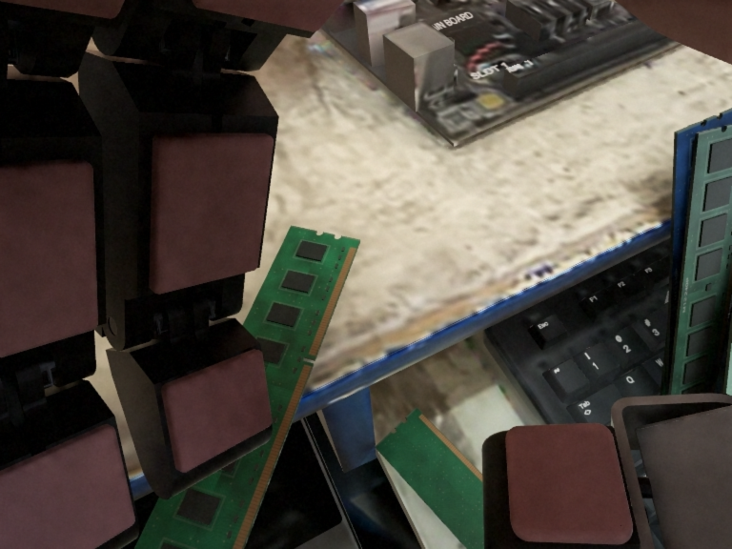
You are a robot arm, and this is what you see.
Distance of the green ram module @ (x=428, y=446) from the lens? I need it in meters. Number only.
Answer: 0.255
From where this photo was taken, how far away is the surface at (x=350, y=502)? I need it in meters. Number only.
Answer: 0.589
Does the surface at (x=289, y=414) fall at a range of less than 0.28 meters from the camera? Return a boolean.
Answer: True
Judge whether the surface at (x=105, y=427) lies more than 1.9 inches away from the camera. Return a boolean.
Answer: True
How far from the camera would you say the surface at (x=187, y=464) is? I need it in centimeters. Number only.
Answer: 10.1
